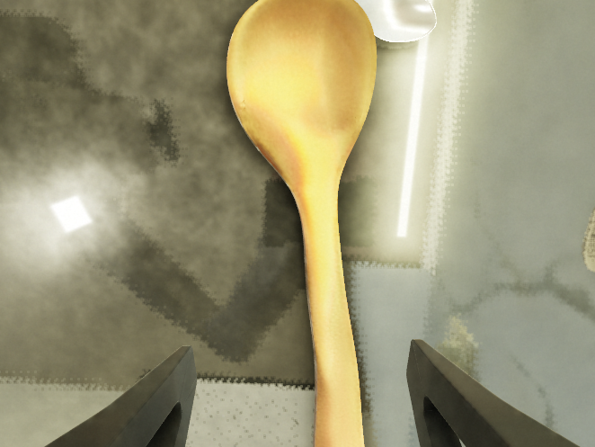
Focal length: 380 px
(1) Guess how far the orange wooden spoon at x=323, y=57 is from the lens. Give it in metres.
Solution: 0.171 metres
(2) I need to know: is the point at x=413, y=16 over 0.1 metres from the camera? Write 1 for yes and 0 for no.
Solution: 1
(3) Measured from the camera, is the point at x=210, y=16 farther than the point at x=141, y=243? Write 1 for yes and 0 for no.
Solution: 0
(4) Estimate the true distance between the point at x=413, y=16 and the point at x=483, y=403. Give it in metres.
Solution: 0.166 metres
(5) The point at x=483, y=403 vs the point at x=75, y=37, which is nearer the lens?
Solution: the point at x=483, y=403
